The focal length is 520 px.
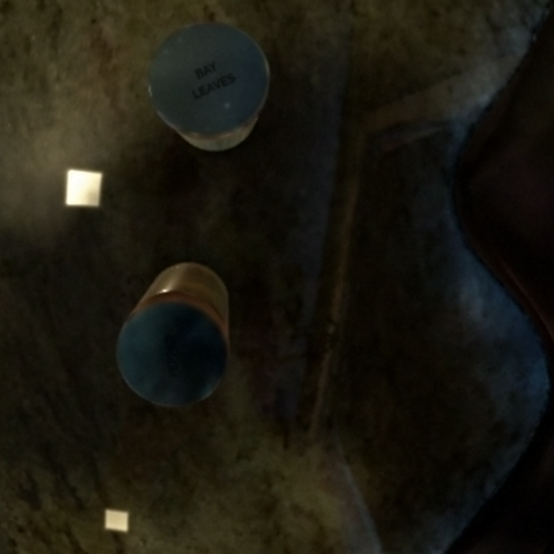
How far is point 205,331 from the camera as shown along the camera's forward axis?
0.642ft

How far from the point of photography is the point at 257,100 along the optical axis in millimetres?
182

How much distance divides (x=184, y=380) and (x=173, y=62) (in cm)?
12.1

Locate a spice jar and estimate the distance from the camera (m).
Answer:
(189, 359), 0.197 m

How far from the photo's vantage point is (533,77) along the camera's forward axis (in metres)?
0.263

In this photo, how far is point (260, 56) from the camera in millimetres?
179

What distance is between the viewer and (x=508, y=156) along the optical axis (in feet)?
0.859

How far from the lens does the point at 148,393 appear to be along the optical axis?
0.651 feet

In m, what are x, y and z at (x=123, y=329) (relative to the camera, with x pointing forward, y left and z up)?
(0.193, 0.059, -0.019)

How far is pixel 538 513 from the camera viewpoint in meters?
0.316

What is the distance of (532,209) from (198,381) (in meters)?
0.190

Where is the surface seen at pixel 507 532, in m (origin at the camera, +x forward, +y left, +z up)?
(0.317, -0.169, -0.176)

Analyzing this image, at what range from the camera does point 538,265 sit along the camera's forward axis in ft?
0.819
